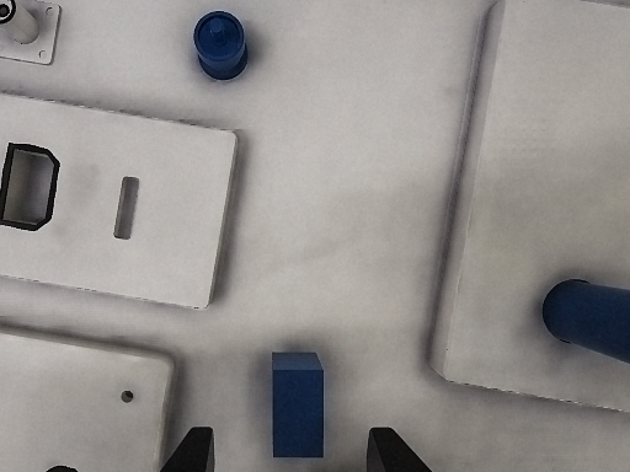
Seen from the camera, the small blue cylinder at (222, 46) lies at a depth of 13 centimeters.
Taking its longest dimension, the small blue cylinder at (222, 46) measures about 2 centimeters.
